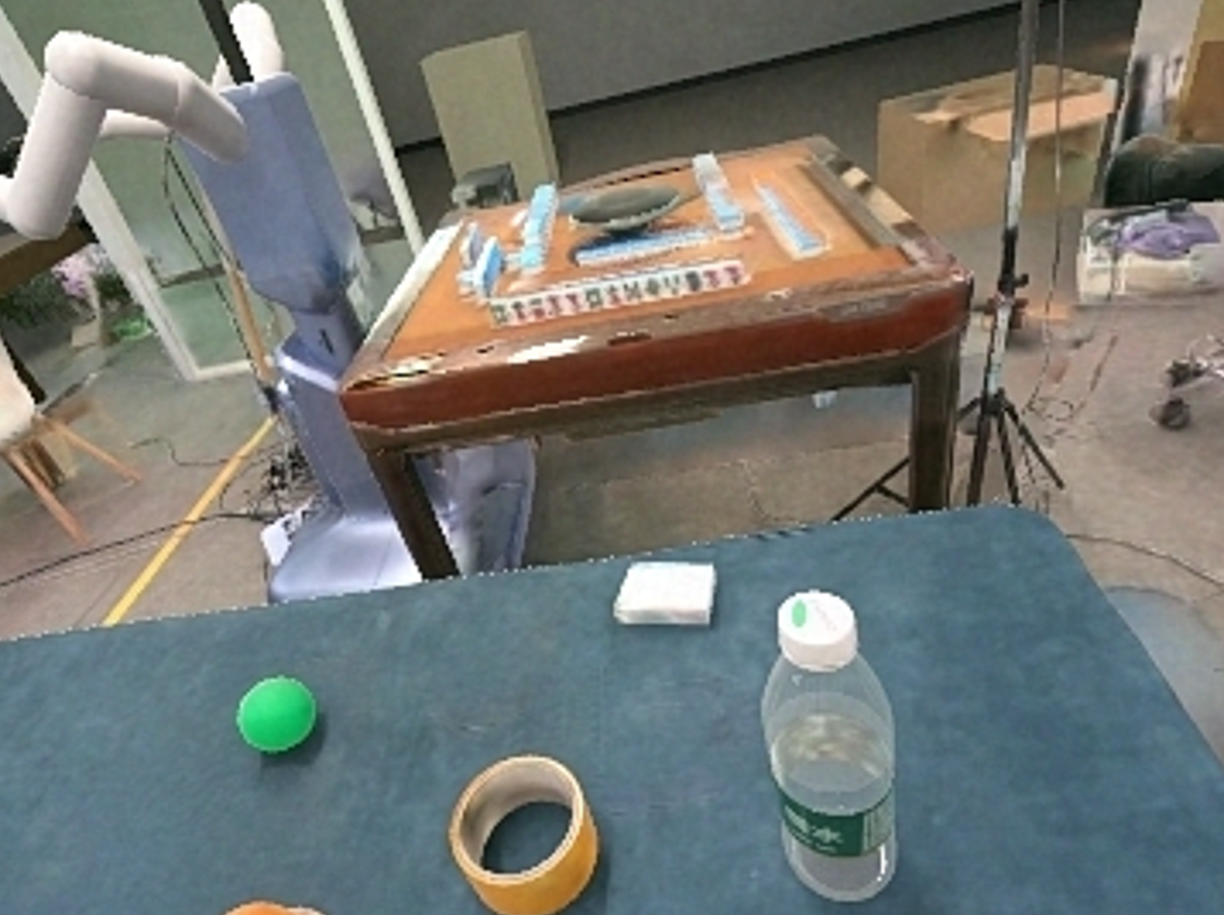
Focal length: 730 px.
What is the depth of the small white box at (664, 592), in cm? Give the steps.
Real size ≈ 8.0 cm
Opposite edges: (621, 592), (712, 592)
Apparent size = 712 - 621 = 91 px
Distance = focal length × real size / apparent size = 730 × 8.0 / 91 = 64.2 cm
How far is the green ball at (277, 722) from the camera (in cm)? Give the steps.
Real size ≈ 5.7 cm
Opposite edges: (277, 678), (277, 750)
Apparent size = 750 - 678 = 72 px
Distance = focal length × real size / apparent size = 730 × 5.7 / 72 = 57.8 cm
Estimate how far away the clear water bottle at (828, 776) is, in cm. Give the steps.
Real size ≈ 6.0 cm
Opposite edges: (772, 776), (894, 776)
Apparent size = 894 - 772 = 122 px
Distance = focal length × real size / apparent size = 730 × 6.0 / 122 = 35.9 cm
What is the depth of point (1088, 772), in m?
0.47
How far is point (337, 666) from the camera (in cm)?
68.2
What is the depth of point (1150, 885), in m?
0.41
